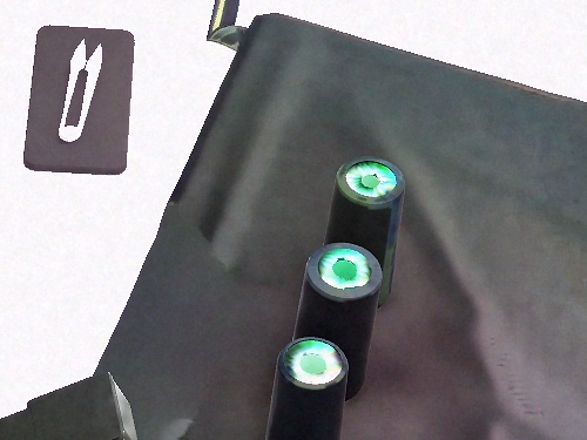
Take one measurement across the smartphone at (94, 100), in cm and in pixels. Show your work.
Actual size ≈ 7.9 cm
Edges: (29, 97), (131, 103)
Size in the image = sqrt((131 - 29)^2 + (103 - 97)^2) = 102 px
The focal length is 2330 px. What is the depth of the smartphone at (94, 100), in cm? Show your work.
Distance = focal length * actual size / size in the image = 2330 * 7.9 / 102 = 180.5 cm
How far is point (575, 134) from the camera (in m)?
1.857
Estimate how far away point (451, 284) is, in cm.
173.0
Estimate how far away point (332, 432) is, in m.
1.534
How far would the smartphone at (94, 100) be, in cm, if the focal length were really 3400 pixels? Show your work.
Distance = focal length * actual size / size in the image = 3400 * 7.9 / 102 = 263.3 cm
